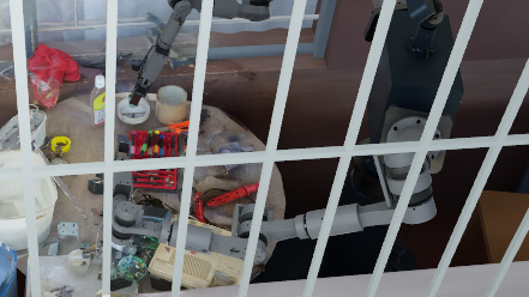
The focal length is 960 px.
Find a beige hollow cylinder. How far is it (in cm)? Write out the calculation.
Position in the image: (166, 104)
Endpoints: (169, 123), (172, 85)
Apparent span = √((172 - 169)² + (123 - 85)²) = 38 px
Physical span ≈ 11.2 cm
Distance from the camera = focal length × physical span / apparent span = 960 × 11.2 / 38 = 282.9 cm
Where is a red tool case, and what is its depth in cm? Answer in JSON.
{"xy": [167, 181], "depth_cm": 260.5}
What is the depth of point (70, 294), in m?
2.355
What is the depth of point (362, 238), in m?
2.621
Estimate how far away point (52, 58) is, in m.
2.802
